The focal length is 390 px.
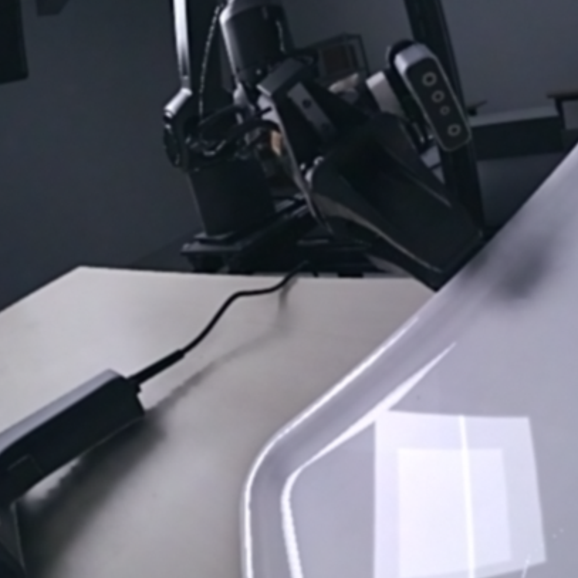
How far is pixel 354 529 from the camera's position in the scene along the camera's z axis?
0.12 m

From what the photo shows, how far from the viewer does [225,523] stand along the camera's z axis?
152 mm

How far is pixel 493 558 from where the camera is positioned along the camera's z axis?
0.241ft

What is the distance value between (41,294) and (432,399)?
29.16 inches

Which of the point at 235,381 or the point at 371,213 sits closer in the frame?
the point at 371,213

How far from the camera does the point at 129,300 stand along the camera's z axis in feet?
1.54

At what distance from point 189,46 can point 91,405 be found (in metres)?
0.36

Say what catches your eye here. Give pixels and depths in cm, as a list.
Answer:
- black scanner cable (149, 374): 25.6 cm
- black barcode scanner (71, 415): 19.8 cm

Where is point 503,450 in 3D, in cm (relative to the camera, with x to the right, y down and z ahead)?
(5.8, 4.9, 9.4)

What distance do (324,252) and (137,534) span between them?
1.207 ft

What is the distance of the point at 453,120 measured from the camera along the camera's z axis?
0.703 ft

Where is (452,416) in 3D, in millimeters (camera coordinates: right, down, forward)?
(52, 45, 118)

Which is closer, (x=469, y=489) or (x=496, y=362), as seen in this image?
(x=469, y=489)

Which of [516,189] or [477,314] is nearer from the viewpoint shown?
[477,314]

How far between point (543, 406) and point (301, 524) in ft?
0.33

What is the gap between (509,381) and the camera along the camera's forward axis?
0.11 metres

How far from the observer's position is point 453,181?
338 mm

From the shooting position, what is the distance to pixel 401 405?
0.14 m
